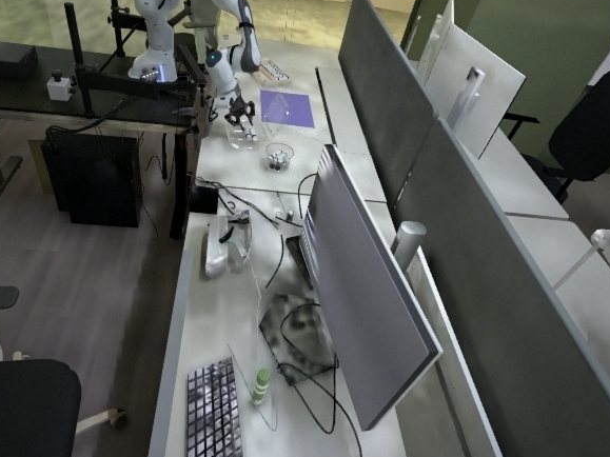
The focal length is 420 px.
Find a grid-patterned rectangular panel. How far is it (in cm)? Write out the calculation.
Pixel: (216, 423)
Endpoints: (187, 423), (238, 423)
Size in the image = 238 − 187 = 51 px
Actual size ≈ 11.5 cm
Distance from the camera = focal length × actual size ÷ size in the image = 420 × 11.5 ÷ 51 = 94.7 cm
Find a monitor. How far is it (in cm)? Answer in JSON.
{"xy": [365, 330], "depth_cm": 87.6}
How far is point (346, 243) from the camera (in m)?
0.953
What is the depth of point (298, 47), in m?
2.735
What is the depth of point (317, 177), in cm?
112.3
